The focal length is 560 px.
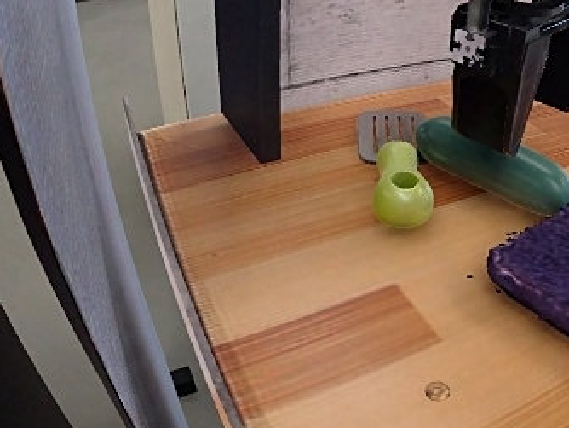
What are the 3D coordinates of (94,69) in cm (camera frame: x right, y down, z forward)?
(-69.0, -50.4, 187.6)

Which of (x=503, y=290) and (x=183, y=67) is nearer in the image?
(x=503, y=290)

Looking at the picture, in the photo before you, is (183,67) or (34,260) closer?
(183,67)

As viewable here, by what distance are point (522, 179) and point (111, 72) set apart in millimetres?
1835

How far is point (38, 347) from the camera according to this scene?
855 millimetres

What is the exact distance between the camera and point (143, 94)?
5.401 ft

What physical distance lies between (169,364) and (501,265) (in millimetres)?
729

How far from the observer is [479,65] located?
0.495 ft

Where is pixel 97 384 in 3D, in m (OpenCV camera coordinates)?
(-0.290, 0.252, 0.791)

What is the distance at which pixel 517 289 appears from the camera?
0.157m

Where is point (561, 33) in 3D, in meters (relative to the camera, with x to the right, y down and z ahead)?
(0.106, -0.072, 0.191)

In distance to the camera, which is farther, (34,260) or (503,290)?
(34,260)

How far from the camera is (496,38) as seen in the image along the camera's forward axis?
150 mm

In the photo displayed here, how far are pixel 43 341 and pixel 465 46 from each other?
0.888 m

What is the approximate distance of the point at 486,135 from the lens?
185mm

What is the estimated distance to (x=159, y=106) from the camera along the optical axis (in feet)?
5.136

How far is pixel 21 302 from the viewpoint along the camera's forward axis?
3.091 ft

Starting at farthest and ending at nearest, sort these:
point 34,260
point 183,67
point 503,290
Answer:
point 34,260 → point 183,67 → point 503,290

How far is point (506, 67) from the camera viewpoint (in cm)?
15.4

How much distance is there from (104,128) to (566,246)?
1456mm

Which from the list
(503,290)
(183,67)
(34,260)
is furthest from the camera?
(34,260)

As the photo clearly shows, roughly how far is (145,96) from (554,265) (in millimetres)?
1601

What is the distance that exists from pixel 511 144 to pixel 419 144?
0.059 m
